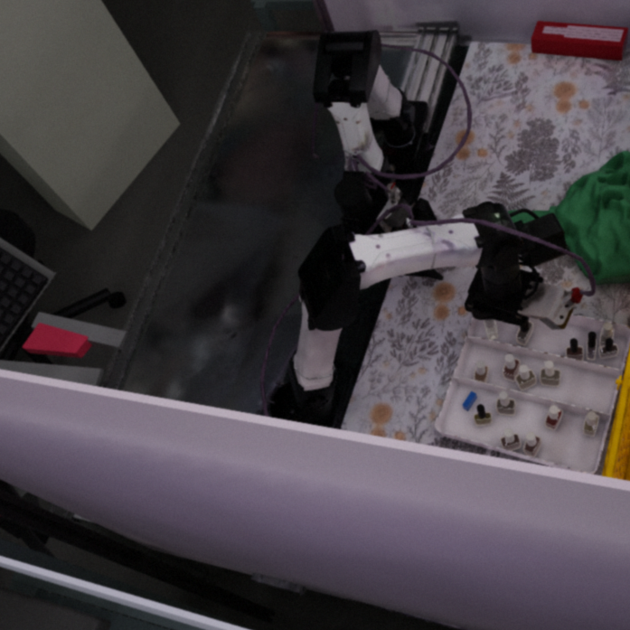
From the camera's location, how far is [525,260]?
120.6 cm

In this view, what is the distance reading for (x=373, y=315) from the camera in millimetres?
1548

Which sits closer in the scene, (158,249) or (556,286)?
(556,286)

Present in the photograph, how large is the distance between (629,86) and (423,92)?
1.376ft

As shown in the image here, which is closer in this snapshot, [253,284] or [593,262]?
[593,262]

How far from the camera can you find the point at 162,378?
1.619 meters

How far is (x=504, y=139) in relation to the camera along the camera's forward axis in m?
1.646

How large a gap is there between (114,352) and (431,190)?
72.5 cm

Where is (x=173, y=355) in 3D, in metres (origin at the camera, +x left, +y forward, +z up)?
(0.283, 1.637, -0.081)

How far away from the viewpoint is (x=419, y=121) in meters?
1.712

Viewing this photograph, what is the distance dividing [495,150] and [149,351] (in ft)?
2.644

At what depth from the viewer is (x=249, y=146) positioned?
72.26 inches

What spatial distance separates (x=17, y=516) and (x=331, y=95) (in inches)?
31.91

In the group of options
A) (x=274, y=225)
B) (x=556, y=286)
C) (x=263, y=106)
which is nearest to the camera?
(x=556, y=286)

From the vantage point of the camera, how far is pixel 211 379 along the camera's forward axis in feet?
5.206

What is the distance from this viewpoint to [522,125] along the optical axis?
5.413 ft

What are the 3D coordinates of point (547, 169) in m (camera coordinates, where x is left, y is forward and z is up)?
(-0.452, 1.586, 0.283)

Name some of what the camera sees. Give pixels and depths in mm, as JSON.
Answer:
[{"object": "red box", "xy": [573, 40], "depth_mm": 1661}]
